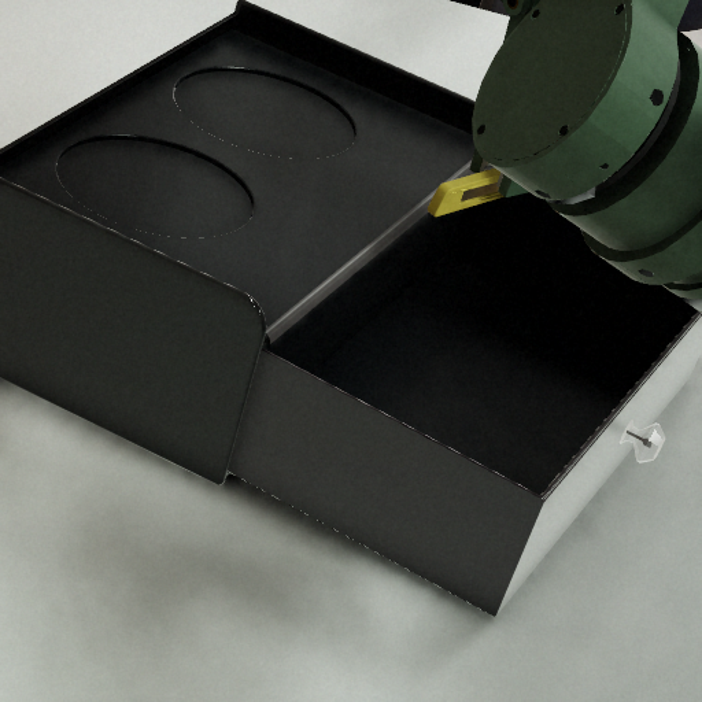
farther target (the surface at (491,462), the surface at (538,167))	The surface at (491,462).
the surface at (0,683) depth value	90 cm.
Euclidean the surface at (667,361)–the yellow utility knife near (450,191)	12 cm.
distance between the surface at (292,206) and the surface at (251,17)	17 cm.
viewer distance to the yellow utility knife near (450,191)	105 cm.
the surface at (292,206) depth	109 cm.
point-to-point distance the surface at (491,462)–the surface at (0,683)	27 cm.
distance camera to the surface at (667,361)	110 cm.
